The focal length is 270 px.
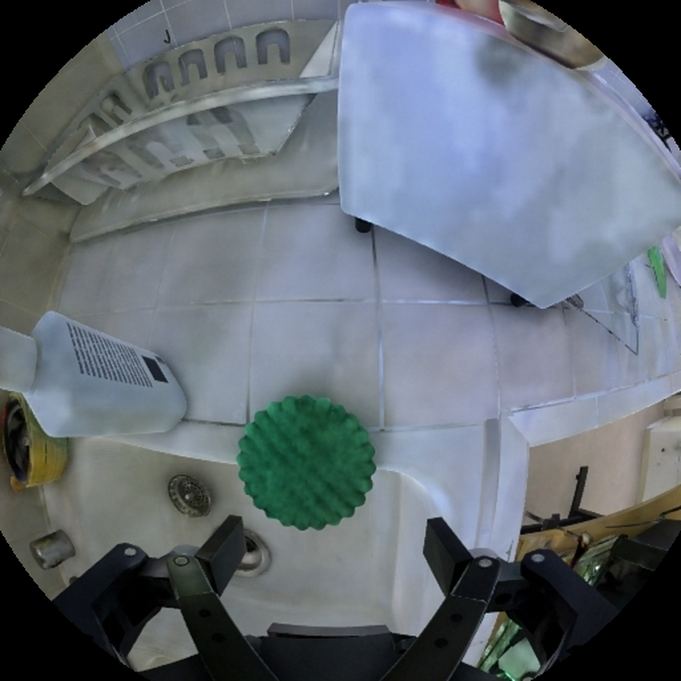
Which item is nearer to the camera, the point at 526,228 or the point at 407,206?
the point at 526,228

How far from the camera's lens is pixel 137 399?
0.460 ft

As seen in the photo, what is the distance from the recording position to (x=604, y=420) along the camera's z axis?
7.96 inches

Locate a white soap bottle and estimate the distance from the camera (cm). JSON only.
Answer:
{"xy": [103, 377], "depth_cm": 11.3}

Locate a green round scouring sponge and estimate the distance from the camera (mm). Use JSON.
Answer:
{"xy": [311, 450], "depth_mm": 162}

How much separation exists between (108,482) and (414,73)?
512 mm

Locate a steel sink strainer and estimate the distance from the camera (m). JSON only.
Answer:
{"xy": [192, 487], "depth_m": 0.356}

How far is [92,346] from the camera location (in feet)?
0.386

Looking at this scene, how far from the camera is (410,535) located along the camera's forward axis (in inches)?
10.36

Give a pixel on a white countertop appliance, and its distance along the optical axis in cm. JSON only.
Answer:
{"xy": [451, 164], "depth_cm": 13.1}

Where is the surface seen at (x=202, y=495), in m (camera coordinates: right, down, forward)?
(-0.229, 0.258, 0.355)

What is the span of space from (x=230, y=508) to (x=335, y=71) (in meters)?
0.572

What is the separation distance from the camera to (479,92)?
0.079 m

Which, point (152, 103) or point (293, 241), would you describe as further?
point (152, 103)

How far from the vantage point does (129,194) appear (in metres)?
0.266

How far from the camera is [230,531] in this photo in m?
0.085

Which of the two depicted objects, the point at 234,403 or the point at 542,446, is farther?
the point at 542,446

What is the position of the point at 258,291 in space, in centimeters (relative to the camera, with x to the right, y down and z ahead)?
(-7.4, -4.4, 23.4)

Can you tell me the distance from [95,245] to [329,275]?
35.2 cm

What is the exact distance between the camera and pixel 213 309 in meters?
0.230

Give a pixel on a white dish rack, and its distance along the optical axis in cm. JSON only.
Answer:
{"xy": [136, 152], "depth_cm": 18.1}

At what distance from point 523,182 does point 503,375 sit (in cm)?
16.9
